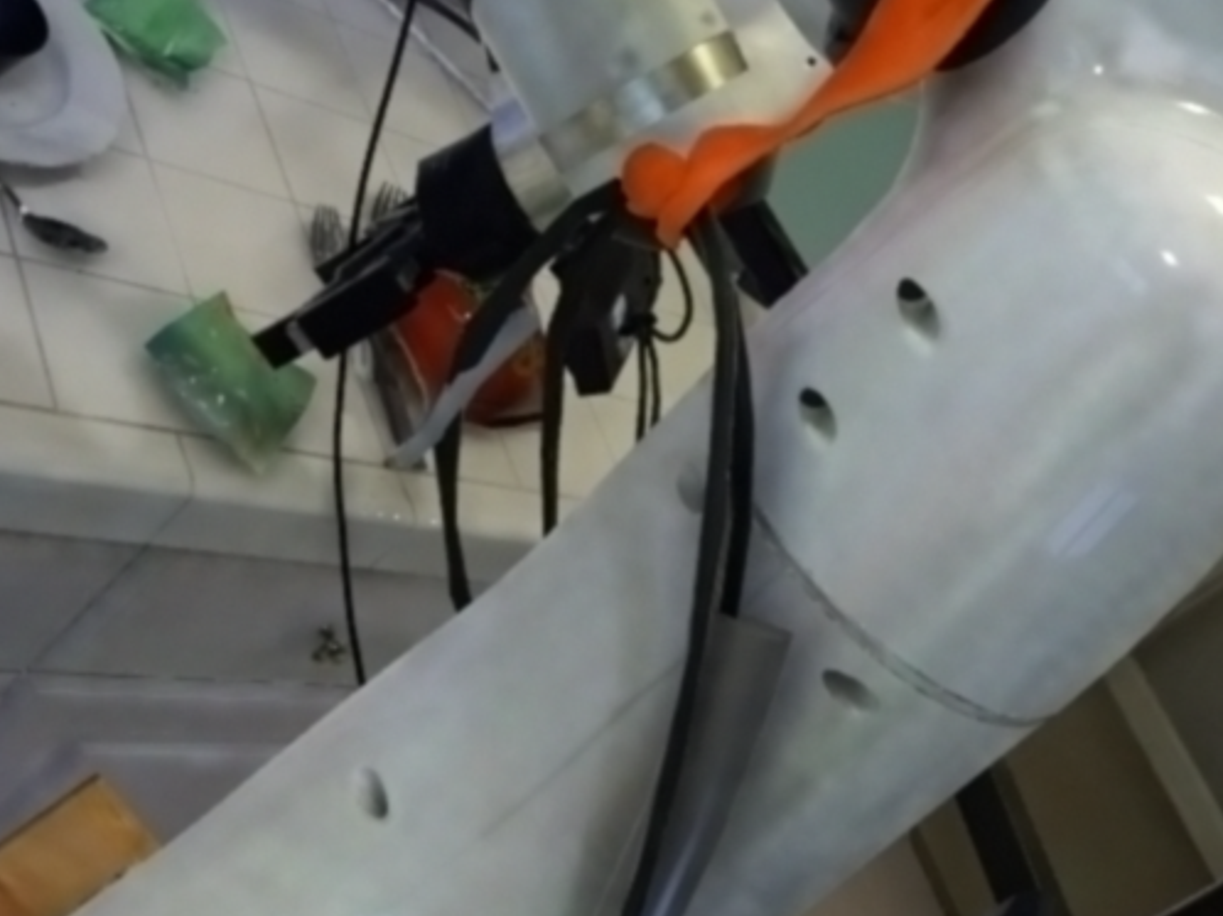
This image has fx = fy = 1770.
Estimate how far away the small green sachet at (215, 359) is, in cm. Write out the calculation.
Real span ≈ 8.8 cm
Opposite edges: (174, 319), (289, 431)
Span in the image = sqrt((289 - 174)^2 + (431 - 319)^2) = 161 px
Depth = focal length * real span / span in the image = 1770 * 8.8 / 161 = 96.7 cm
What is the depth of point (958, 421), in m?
0.336
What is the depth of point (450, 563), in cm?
45.1
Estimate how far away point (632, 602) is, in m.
0.378
